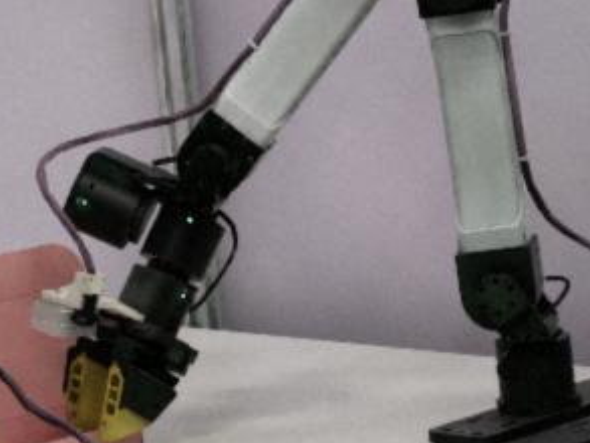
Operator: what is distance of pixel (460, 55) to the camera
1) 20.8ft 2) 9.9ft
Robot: 2
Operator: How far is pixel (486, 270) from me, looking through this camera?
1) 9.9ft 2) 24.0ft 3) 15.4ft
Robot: 1
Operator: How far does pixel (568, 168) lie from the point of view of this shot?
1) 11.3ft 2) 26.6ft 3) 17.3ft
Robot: 1
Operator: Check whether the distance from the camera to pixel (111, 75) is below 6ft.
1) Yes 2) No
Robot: 2
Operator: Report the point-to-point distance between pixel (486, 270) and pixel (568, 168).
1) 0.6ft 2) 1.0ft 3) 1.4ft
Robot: 3
